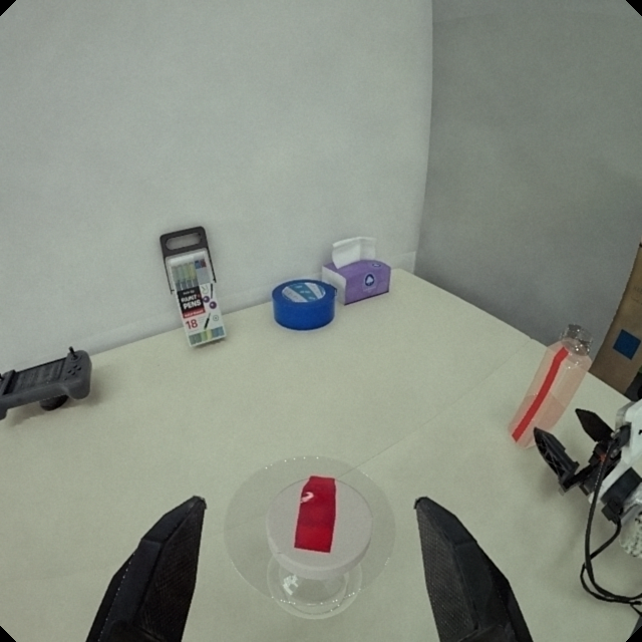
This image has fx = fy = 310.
### Camera distance of the white bottle cap located at (338, 516)? No need to be exact.
From where the picture was taken, the white bottle cap located at (338, 516) is about 4 inches away.

### Estimate the true distance between the blue tape roll located at (298, 298) and the white bottle cap located at (338, 516). No need to be exact.
The actual distance between the blue tape roll located at (298, 298) and the white bottle cap located at (338, 516) is close to 21 inches.

### Depth-wise, the purple tissue pack located at (366, 282) or the dark gray game controller located at (61, 379): which comes first?
Comparing how far the purple tissue pack located at (366, 282) and the dark gray game controller located at (61, 379) are from the camera, the nearer is the dark gray game controller.

